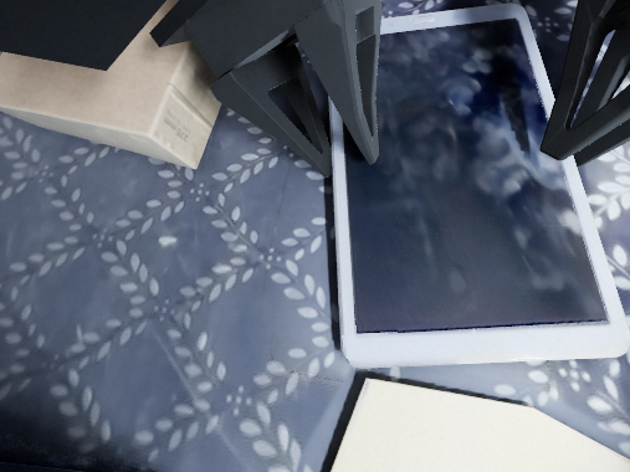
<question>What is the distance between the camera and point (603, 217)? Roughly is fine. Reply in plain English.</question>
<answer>It's roughly 13 centimetres from the lens.</answer>
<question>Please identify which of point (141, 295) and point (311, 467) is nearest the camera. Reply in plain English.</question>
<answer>Closer: point (311, 467)</answer>
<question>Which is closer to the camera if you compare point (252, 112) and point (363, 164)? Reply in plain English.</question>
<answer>I'd say point (252, 112).</answer>
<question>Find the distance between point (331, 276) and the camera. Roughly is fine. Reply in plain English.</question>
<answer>Approximately 16 centimetres.</answer>
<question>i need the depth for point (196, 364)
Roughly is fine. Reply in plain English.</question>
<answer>Maybe 16 centimetres.</answer>
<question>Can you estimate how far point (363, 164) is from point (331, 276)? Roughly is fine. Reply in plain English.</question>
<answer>It comes to 8 centimetres.</answer>
